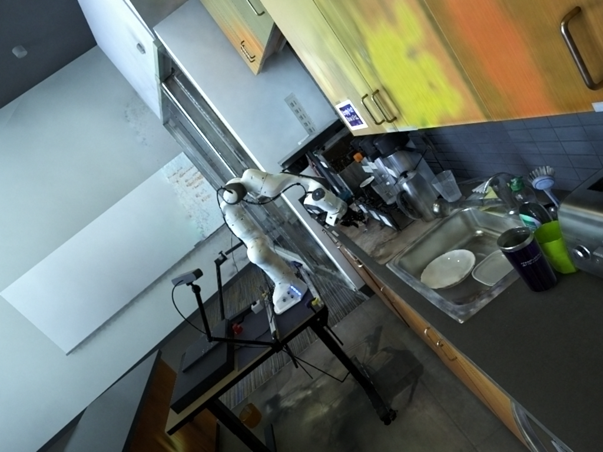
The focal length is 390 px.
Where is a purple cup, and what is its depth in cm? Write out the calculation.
Pixel: (528, 257)
Edges: (509, 229), (548, 289)
Span in pixels = √((548 - 509)² + (289 - 229)²) = 72 px
True span ≈ 17.2 cm
Depth = focal length · true span / span in pixels = 390 · 17.2 / 72 = 93.2 cm
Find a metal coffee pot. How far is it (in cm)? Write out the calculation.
Pixel: (420, 203)
Edges: (401, 210), (431, 188)
Span in pixels = √((431 - 401)² + (210 - 188)²) = 37 px
True span ≈ 15.2 cm
Depth = focal length · true span / span in pixels = 390 · 15.2 / 37 = 160.2 cm
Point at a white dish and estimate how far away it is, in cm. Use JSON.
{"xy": [453, 269], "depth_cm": 149.5}
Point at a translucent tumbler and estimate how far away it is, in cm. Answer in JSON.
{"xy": [449, 192], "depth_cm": 161.9}
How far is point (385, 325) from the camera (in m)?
2.746
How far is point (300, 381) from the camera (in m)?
2.856
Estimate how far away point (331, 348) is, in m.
2.166
